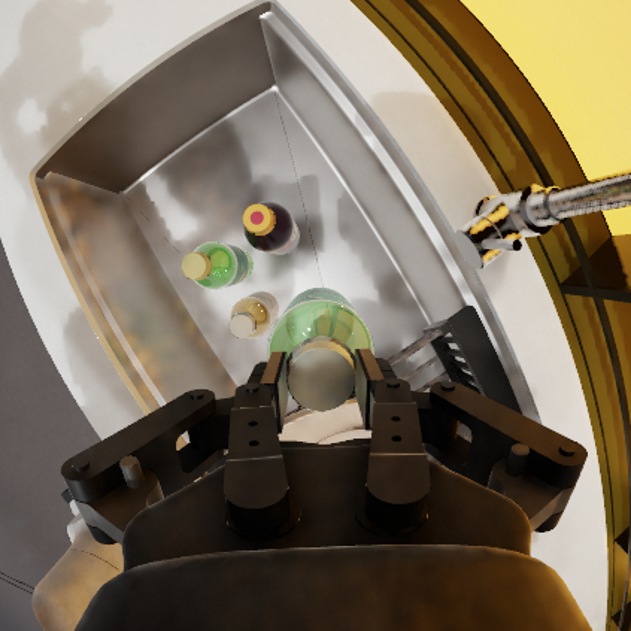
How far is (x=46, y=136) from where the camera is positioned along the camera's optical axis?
1.017 feet

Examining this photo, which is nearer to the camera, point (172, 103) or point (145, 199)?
point (172, 103)

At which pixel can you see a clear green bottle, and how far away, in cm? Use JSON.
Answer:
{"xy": [231, 269], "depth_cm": 41.4}

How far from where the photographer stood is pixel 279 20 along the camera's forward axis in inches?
12.68

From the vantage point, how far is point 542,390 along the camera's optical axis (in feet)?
1.160

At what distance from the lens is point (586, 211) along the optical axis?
176mm

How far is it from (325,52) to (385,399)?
1.211ft

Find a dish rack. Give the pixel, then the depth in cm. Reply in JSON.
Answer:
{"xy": [470, 340], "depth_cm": 37.9}

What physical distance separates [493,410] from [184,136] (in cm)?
61.8

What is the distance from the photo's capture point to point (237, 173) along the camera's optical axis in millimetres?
547

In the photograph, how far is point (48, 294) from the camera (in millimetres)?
341

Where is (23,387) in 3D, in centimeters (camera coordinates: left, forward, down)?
(146.0, 126.3, 40.6)

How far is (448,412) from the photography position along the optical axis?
0.100 meters

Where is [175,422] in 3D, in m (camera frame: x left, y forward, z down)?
(0.041, 0.092, 0.032)

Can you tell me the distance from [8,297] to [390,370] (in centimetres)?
185.7

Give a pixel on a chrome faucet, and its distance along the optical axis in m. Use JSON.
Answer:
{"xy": [494, 228], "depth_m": 0.257}

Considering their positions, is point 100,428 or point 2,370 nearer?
point 100,428

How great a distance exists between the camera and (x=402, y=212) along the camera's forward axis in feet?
1.286

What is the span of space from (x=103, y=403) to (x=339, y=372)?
359 mm

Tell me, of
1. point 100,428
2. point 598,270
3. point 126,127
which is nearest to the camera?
point 598,270
